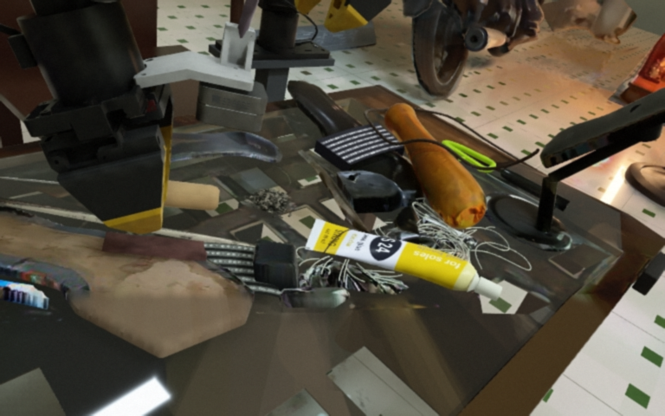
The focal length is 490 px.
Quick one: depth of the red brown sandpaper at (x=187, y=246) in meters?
0.377 m
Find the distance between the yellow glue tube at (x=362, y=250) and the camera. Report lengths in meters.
0.409 m
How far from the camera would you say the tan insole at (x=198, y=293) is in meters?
0.338 m
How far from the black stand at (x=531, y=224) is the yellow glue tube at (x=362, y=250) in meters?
0.225 m
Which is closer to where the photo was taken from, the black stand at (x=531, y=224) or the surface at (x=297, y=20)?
The black stand at (x=531, y=224)
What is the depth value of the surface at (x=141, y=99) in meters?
0.280 m
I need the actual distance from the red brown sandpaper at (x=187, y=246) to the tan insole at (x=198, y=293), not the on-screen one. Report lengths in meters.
0.053 m
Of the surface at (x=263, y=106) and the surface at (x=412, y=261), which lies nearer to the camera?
The surface at (x=263, y=106)
